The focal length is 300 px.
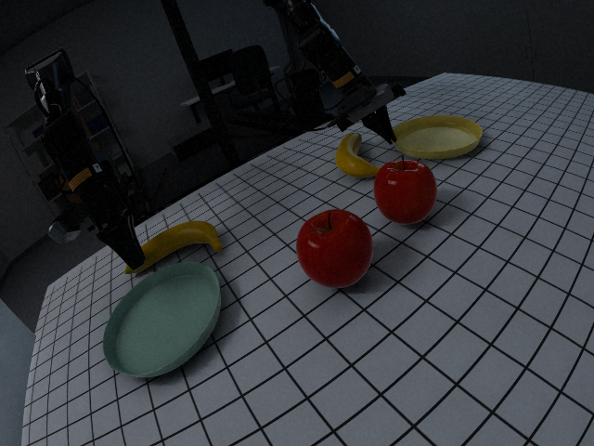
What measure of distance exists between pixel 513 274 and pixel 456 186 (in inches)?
7.24

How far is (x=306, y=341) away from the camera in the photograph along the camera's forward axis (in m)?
0.28

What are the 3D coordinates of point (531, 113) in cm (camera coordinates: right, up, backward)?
(54.4, 25.3, -51.9)

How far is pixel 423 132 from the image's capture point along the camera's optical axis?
1.866 feet

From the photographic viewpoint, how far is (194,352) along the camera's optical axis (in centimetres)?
29.1

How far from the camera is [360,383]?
22.5cm

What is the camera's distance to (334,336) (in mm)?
271

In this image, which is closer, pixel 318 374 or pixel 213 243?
pixel 318 374

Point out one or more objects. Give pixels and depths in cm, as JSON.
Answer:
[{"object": "light green plate", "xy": [160, 345], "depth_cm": 31.8}, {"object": "yellow plate", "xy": [412, 134], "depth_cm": 57.5}]

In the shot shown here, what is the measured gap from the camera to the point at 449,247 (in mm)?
313

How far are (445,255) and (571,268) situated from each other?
5.88 inches

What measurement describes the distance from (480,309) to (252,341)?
22.9 centimetres

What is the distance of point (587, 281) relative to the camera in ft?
0.66

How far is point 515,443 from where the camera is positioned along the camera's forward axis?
0.438 feet

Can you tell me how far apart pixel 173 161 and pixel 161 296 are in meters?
0.92

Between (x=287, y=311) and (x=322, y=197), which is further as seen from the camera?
(x=322, y=197)

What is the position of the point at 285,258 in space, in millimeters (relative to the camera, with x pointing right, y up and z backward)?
(-15, -46, -390)
